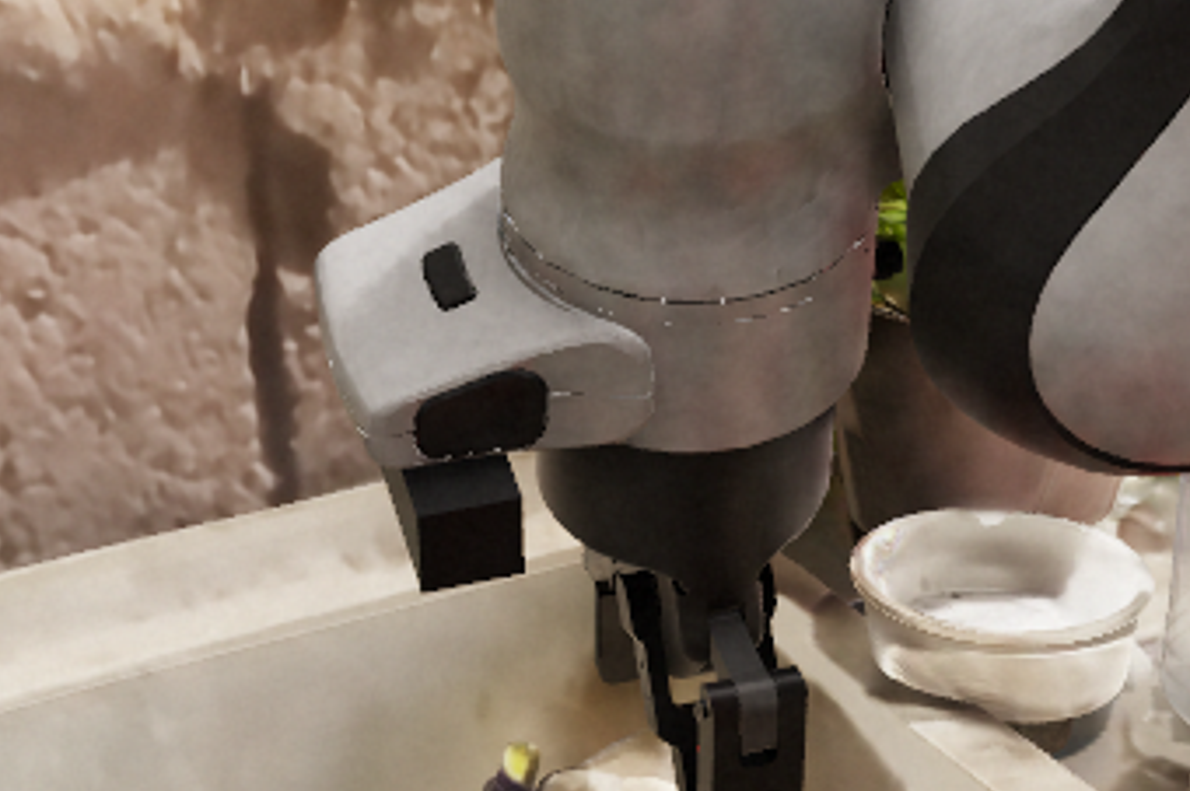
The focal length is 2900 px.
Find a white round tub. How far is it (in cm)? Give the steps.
Pixel: (1034, 621)
Edges: (851, 561), (1130, 650)
Span in the image = √((1130 - 851)² + (650 - 561)²) = 293 px
Actual span ≈ 7.8 cm
Depth = focal length · actual span / span in the image = 2900 · 7.8 / 293 = 77.2 cm
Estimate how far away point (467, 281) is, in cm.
67.0
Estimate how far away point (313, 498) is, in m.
0.862
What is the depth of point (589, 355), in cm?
65.4
